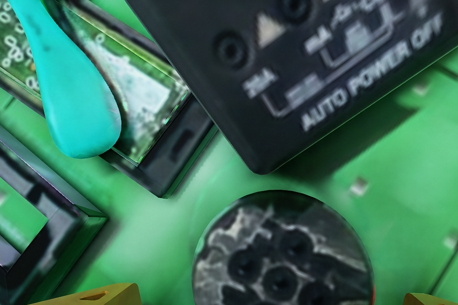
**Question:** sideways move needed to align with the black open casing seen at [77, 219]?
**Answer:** About 0.071m left.

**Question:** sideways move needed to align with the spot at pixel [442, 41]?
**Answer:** About 0.054m right.

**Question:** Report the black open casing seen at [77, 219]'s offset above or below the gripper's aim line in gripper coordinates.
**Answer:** It's 0.016m up.

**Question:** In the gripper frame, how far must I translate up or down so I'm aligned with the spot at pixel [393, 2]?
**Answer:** It's 0.086m up in the gripper's frame.

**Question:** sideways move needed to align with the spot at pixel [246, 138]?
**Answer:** About 0.007m left.

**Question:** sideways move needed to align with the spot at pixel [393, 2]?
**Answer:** About 0.035m right.

